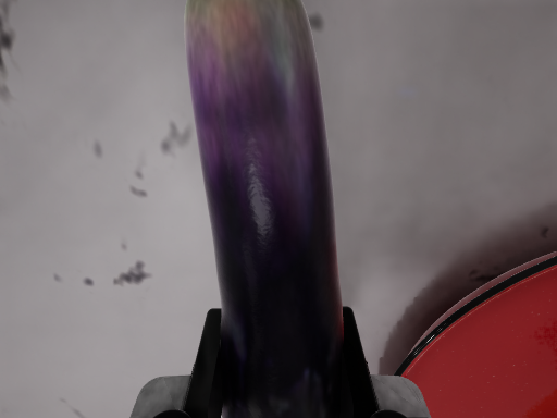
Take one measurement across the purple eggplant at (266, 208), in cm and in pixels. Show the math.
Physical span ~ 2.9 cm
Edge pixels: (209, 214), (333, 201)
Apparent span = sqrt((333 - 209)**2 + (214 - 201)**2) = 125 px
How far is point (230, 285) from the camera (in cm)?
8.9
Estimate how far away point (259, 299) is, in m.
0.09
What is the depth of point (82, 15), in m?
0.13
